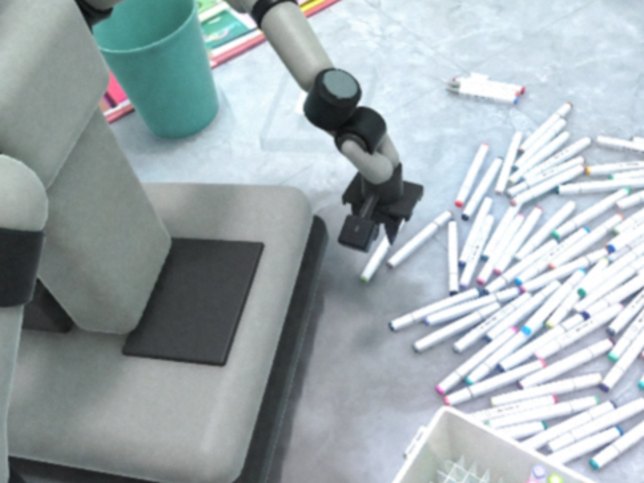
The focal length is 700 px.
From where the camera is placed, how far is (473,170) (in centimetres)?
127.1

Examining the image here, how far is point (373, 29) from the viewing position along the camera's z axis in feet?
5.325

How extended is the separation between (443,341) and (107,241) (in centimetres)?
52.9

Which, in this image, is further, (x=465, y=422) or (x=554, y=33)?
(x=554, y=33)

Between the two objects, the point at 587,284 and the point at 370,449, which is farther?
the point at 587,284

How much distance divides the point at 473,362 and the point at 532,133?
1.649 feet

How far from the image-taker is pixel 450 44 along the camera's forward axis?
153.6 cm

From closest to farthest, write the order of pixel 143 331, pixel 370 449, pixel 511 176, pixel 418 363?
1. pixel 143 331
2. pixel 370 449
3. pixel 418 363
4. pixel 511 176

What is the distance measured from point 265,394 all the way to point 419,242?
0.401m

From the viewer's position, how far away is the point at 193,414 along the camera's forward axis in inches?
33.36

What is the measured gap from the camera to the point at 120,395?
88.3cm

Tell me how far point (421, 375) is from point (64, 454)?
1.667 ft

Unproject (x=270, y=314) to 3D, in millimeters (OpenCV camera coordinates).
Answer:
(-69, 98, 944)

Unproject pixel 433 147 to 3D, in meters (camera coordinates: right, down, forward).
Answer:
(0.209, -0.179, 1.349)

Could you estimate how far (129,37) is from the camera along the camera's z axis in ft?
4.852

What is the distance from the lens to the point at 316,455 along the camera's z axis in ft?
3.281

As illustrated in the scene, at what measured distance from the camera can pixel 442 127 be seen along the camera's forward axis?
54.27 inches

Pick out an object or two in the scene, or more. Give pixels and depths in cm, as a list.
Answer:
- white marker [481,386]: 100.8 cm
